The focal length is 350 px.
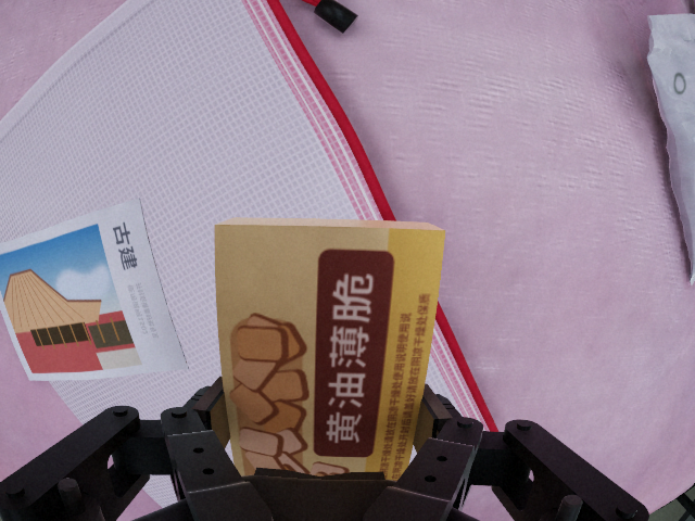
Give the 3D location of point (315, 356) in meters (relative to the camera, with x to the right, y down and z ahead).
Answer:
(-0.011, 0.032, 0.114)

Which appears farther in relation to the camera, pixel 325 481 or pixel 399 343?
pixel 399 343

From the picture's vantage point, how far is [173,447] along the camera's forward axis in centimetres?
6.6

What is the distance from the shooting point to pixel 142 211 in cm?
14.7

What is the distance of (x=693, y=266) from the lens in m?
0.174

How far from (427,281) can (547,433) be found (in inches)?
2.44

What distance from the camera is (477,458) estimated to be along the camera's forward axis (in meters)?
0.089

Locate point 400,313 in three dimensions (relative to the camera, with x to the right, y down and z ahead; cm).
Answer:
(1.7, 1.7, 11.2)

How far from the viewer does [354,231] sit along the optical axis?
4.17 inches

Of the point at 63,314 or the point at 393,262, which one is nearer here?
the point at 393,262

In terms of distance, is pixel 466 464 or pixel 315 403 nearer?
pixel 466 464

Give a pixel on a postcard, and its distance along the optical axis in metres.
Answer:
(108,299), 0.155 metres

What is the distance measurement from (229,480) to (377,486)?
0.106ft

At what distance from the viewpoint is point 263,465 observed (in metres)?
0.125

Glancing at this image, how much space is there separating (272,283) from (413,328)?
0.158ft

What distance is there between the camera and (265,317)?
111 millimetres

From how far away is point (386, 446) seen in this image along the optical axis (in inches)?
4.91

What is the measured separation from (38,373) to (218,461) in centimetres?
20.8
